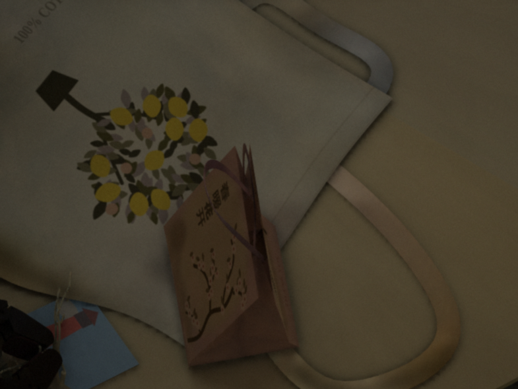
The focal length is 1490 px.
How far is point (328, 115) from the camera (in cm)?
162.1
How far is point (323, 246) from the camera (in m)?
1.577
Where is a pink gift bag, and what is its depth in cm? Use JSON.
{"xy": [207, 235], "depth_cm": 143.8}
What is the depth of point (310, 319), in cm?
154.6
